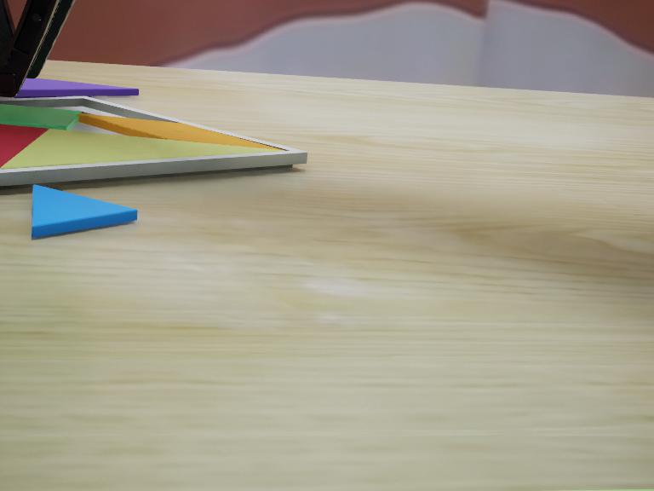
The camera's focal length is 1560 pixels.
> What's the camera depth reading for pixel (x=54, y=407)? Tell me briefly.
Pixel (x=54, y=407) has a depth from the camera of 27.4 centimetres.
> What's the camera depth reading for pixel (x=94, y=340)? Tell me briefly.
Pixel (x=94, y=340) has a depth from the camera of 31.7 centimetres.
> What's the camera depth reading for pixel (x=192, y=79)? Tell me briefly.
Pixel (x=192, y=79) has a depth from the camera of 76.6 centimetres.
> What's the camera depth reading for pixel (x=259, y=112)? Tell me briefly.
Pixel (x=259, y=112) has a depth from the camera of 67.2 centimetres.
> What's the camera depth reading for pixel (x=3, y=124)? Tell me briefly.
Pixel (x=3, y=124) has a depth from the camera of 53.4 centimetres.
> What's the camera depth reading for pixel (x=450, y=384)? Tell me briefly.
Pixel (x=450, y=384) has a depth from the camera of 31.0 centimetres.
> 33 centimetres — is pixel (x=144, y=167) closer than that to the camera? (yes/no)
no
